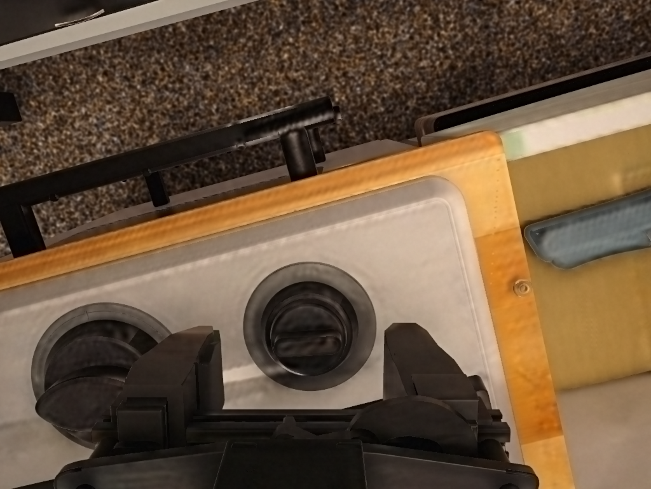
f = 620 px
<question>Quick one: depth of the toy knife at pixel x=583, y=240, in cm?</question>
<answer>32.3</answer>
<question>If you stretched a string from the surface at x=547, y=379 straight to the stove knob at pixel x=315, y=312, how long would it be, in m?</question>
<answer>0.102</answer>
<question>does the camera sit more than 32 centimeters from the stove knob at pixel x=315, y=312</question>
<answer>No</answer>
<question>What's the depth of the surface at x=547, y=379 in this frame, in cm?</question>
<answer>24.8</answer>
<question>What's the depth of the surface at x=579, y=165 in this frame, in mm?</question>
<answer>329</answer>
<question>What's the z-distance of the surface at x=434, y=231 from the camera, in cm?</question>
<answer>22.5</answer>
